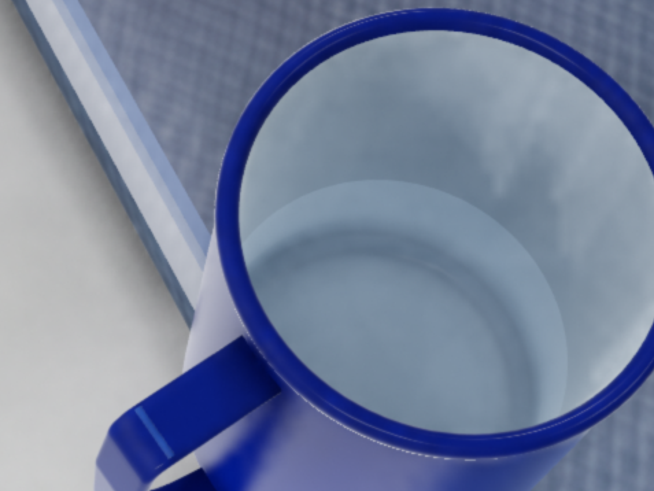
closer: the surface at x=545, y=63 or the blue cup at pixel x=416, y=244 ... the surface at x=545, y=63
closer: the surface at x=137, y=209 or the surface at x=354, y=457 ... the surface at x=354, y=457
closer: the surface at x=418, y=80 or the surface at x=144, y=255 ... the surface at x=418, y=80
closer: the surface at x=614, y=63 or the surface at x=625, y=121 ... the surface at x=625, y=121
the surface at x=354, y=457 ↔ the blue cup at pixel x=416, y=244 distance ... 0.094 m
